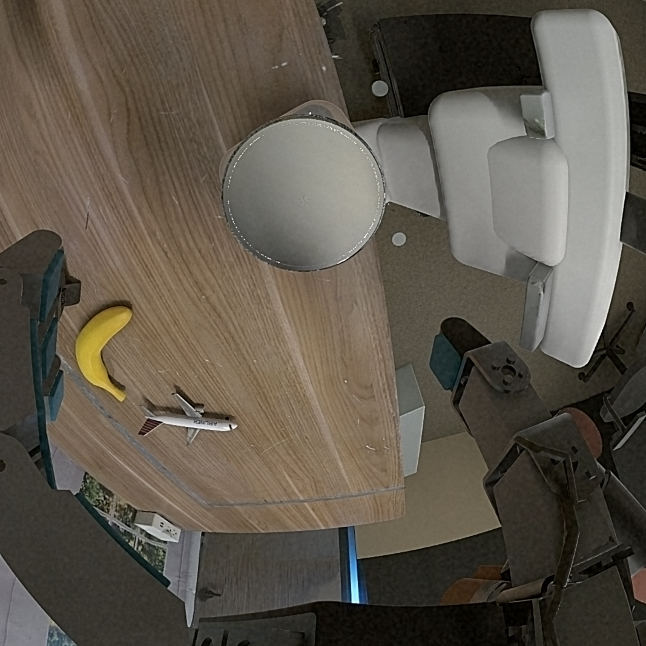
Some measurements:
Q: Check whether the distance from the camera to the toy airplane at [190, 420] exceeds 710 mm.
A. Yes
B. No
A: B
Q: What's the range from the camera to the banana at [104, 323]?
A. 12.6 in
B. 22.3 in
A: A
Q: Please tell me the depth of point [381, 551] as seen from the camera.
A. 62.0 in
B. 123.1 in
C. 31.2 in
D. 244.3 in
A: A
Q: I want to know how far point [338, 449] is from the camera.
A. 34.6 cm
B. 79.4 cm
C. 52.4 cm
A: C
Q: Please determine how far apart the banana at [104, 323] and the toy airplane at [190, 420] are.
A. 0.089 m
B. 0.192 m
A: B
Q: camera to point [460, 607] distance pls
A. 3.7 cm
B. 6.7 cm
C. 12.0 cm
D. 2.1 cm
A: B
